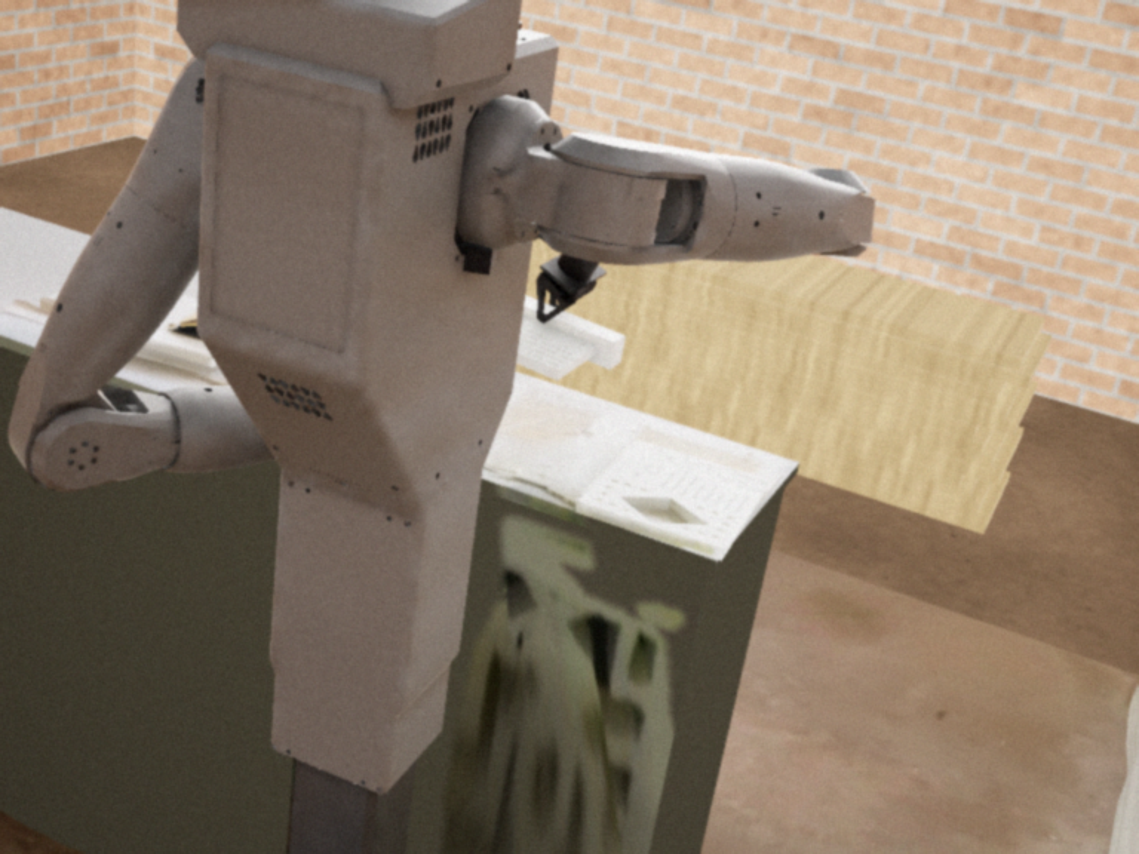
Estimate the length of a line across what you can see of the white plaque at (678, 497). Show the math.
Real size ≈ 22.6 cm
Endpoints: (602, 472), (747, 520)
Size in the image = √((747 - 602)² + (520 - 472)²) = 153 px
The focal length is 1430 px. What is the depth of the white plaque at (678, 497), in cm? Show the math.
Distance = focal length × real size / size in the image = 1430 × 22.6 / 153 = 211.2 cm
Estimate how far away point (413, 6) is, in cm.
120.7
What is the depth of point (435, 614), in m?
1.68
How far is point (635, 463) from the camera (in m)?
2.15
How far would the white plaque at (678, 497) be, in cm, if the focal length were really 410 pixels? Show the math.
Distance = focal length × real size / size in the image = 410 × 22.6 / 153 = 60.6 cm
